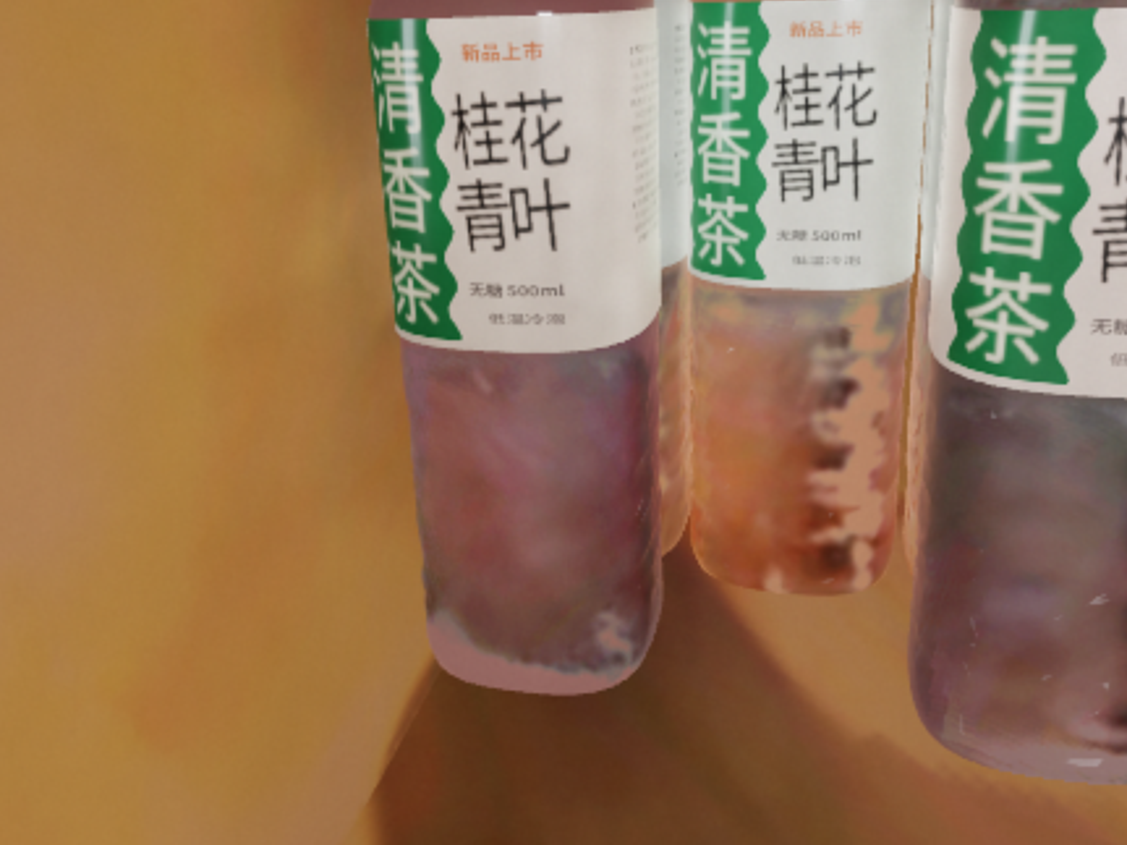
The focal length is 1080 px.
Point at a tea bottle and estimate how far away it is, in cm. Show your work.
Position in the image: (568, 375)
Edge pixels: (392, 289), (661, 275)
Span in pixels = √((661 - 392)² + (289 - 275)²) = 269 px
True span ≈ 6.0 cm
Depth = focal length × true span / span in pixels = 1080 × 6.0 / 269 = 24.1 cm
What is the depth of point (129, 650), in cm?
16.9
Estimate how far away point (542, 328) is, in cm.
22.7
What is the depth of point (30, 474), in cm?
14.9
